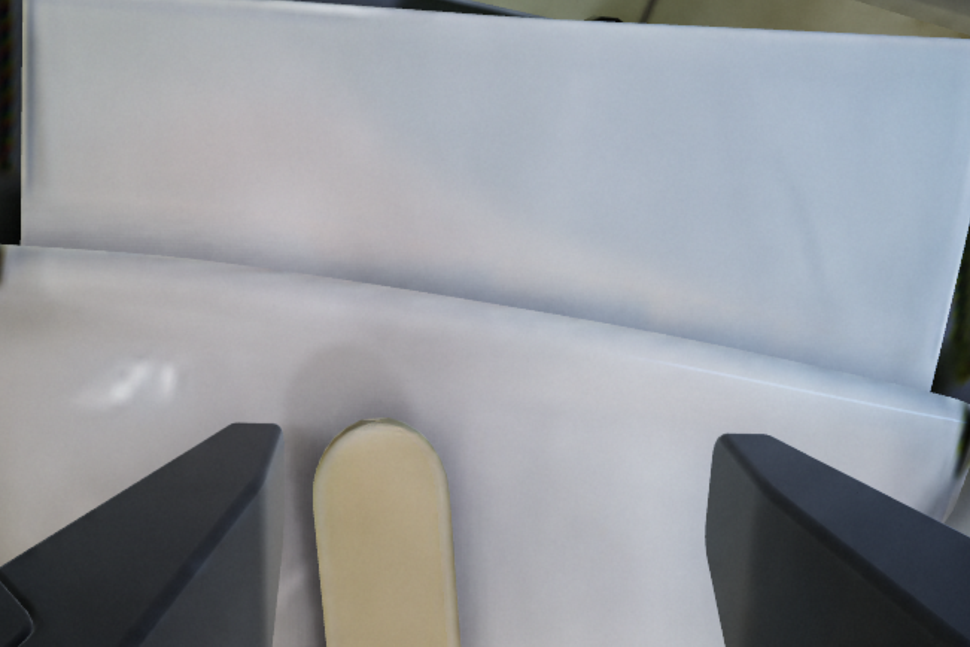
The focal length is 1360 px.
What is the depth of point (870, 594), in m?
0.078
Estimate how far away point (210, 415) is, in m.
0.147
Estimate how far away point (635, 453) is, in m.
0.151
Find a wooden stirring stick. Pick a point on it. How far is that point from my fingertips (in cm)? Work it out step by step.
Where the fingertips would meet: at (496, 492), depth: about 11.0 cm
Wooden stirring stick: at (370, 476), depth: about 13.6 cm
Ahead = object depth - fingertip depth = 13.6 - 11.0 = 2.6 cm
Right of the fingertips: about -1.1 cm
Down from the fingertips: about 0.4 cm
Straight-line distance = sqrt(ahead^2 + right^2 + down^2) = sqrt(2.6^2 + (-1.1)^2 + 0.4^2) = 2.9 cm
